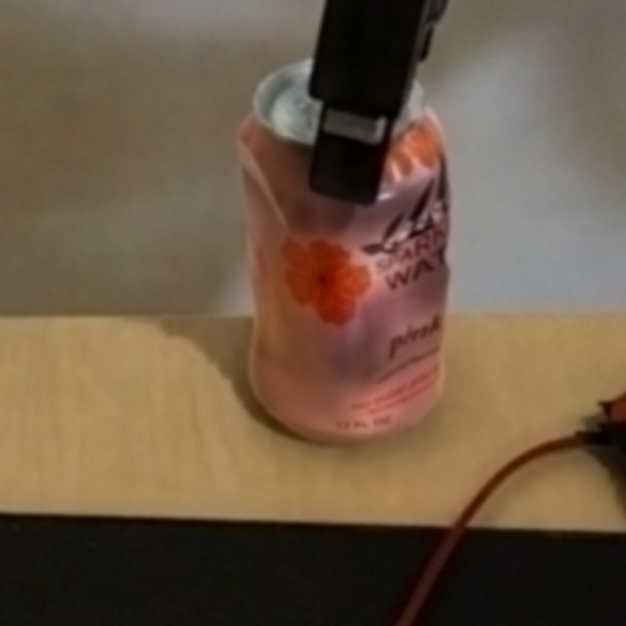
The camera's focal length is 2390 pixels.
From where this photo was taken, how far away is the red cable @ [408, 620]?
a) 1830 mm
b) 1147 mm
c) 719 mm
c
From where this photo was taken, how far away is pixel [201, 271]?
a) 298 mm
b) 611 mm
c) 1250 mm
d) 146 mm
c
From where this photo was taken, how far away is pixel [574, 340]?
a) 852 mm
b) 1848 mm
a
From where this photo was taken, how far away is pixel [106, 371]?
a) 1578 mm
b) 2990 mm
c) 833 mm
d) 439 mm
c
From where this photo was taken, how far away is pixel [355, 46]?
a) 654 mm
b) 368 mm
a
